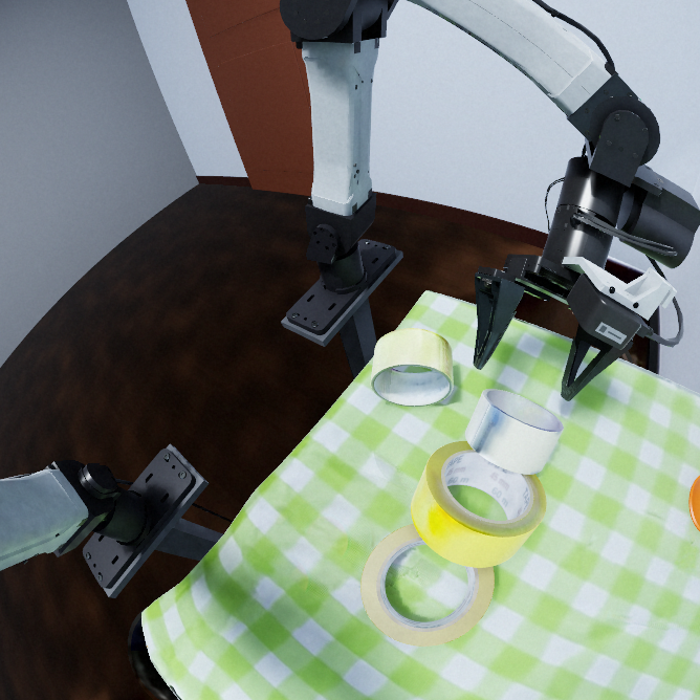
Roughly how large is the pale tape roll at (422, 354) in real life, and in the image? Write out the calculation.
Physical span ≈ 7.9 cm
Edge pixels: (372, 367), (452, 367)
Span in the image = 452 - 372 = 80 px
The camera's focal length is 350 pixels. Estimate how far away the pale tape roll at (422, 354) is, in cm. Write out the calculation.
Distance from the camera = focal length × physical span / span in the image = 350 × 7.9 / 80 = 34.6 cm
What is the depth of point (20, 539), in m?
0.121
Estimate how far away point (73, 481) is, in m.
0.223
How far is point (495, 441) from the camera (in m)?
0.262
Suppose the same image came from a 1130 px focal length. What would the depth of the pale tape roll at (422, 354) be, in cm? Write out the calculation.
Distance from the camera = focal length × physical span / span in the image = 1130 × 7.9 / 80 = 111.6 cm
